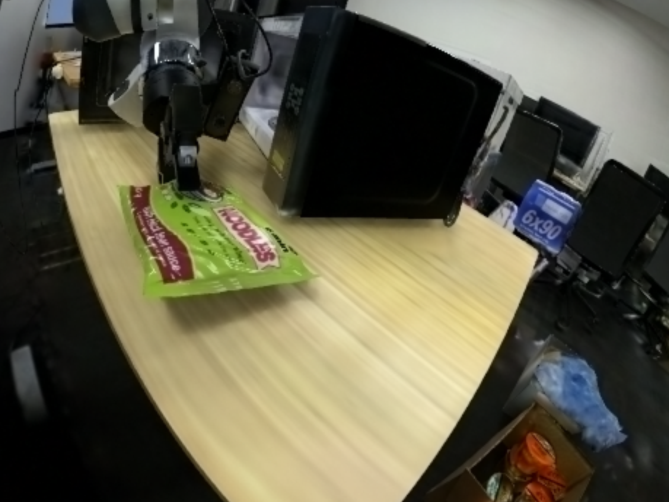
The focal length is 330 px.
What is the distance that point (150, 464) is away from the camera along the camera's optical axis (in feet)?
1.975

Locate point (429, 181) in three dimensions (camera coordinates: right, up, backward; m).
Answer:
(0.136, 0.099, -0.453)

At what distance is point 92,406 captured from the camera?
65.1 cm

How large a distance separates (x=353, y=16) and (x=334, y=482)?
38.9 cm

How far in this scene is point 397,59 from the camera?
31.6 centimetres

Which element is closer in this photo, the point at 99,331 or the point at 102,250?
the point at 102,250

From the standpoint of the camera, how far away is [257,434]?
182 mm

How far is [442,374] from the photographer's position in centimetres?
26.7

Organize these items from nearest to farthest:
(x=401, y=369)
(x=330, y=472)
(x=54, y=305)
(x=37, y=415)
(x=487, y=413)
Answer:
(x=330, y=472)
(x=401, y=369)
(x=37, y=415)
(x=54, y=305)
(x=487, y=413)

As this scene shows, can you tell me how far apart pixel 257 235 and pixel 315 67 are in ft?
0.587

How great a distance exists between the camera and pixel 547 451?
71.7 centimetres

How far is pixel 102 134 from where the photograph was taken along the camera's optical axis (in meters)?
0.481

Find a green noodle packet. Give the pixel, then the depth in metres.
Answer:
(172,247), 0.221 metres

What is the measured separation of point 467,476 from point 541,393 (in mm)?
516

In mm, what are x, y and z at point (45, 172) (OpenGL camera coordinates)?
(-1726, 455, -1397)

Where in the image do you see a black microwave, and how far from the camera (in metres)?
[346, 102], 0.329 metres

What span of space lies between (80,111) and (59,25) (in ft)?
3.291

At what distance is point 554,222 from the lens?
90.4cm

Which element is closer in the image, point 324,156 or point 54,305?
point 324,156
